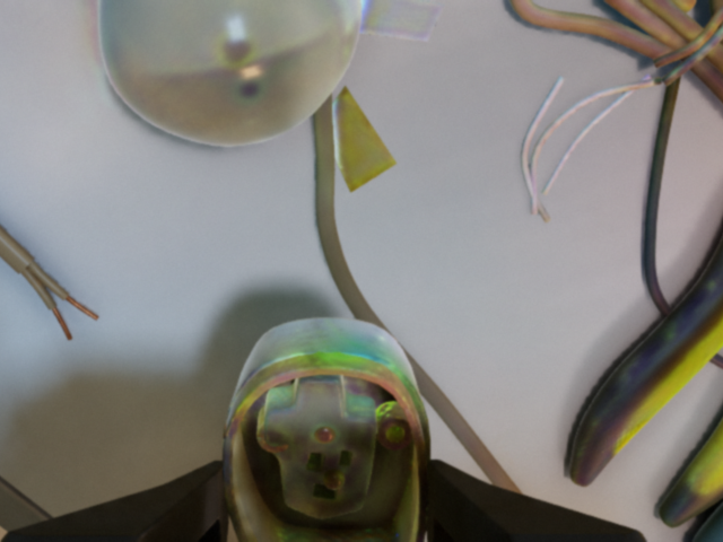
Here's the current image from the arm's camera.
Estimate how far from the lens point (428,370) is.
approximately 27.5 centimeters
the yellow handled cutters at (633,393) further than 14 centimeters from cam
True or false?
true
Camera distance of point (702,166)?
approximately 25.8 centimeters
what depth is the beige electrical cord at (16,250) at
approximately 25.3 centimeters
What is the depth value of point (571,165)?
approximately 25.7 centimeters
